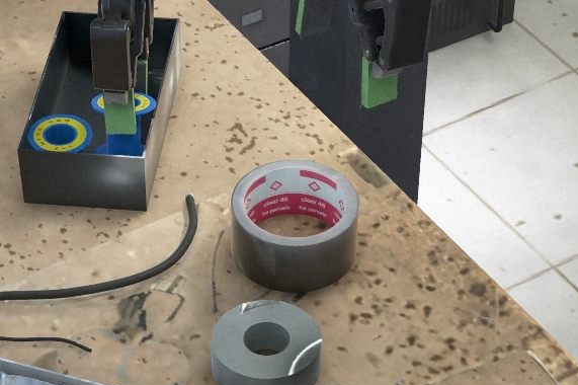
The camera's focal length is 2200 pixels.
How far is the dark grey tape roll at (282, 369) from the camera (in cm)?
157.4
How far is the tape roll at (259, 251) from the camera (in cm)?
165.0
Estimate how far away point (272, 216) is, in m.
1.731
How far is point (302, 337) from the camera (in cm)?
159.5
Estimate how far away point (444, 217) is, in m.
2.911
